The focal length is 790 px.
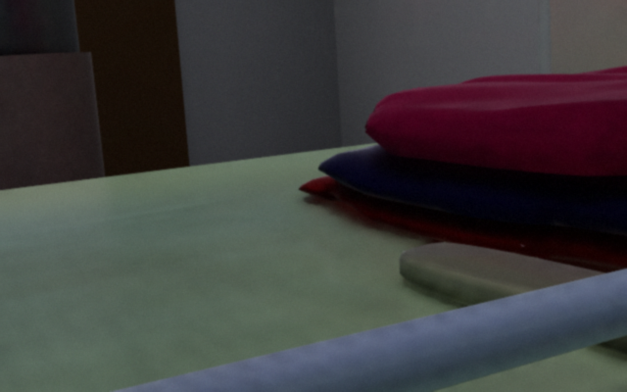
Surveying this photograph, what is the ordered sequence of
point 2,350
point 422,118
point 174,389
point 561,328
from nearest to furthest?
point 174,389 < point 561,328 < point 2,350 < point 422,118

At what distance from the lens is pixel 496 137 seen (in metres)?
0.285

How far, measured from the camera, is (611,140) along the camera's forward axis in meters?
0.255

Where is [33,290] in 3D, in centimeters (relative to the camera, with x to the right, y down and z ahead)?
(-10.2, 3.5, 28.8)

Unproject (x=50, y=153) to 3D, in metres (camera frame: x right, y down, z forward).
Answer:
(-0.227, -0.037, 0.680)

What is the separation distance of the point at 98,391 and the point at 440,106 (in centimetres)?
20.7

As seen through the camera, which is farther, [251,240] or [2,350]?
[251,240]

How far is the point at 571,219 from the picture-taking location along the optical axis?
268 mm

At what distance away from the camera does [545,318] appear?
14.7cm

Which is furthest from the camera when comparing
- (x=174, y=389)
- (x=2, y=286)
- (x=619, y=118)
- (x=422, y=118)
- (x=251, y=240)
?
(x=251, y=240)

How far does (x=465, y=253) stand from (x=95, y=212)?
0.248 meters

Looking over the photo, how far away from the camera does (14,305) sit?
271 millimetres

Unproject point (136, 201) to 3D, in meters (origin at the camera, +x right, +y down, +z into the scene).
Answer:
(-0.105, 0.003, 0.466)

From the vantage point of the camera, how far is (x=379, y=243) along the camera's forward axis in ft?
1.071

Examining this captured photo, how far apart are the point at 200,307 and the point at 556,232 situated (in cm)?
12.9

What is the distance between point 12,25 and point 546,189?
0.526 meters

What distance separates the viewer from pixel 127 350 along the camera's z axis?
22.1 centimetres

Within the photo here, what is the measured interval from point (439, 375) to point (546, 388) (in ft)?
0.181

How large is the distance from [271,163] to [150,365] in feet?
1.302

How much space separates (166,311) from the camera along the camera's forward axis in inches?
10.01

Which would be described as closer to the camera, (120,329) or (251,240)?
(120,329)

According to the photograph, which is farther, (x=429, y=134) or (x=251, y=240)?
(x=251, y=240)

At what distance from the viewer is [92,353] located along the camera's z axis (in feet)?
0.724
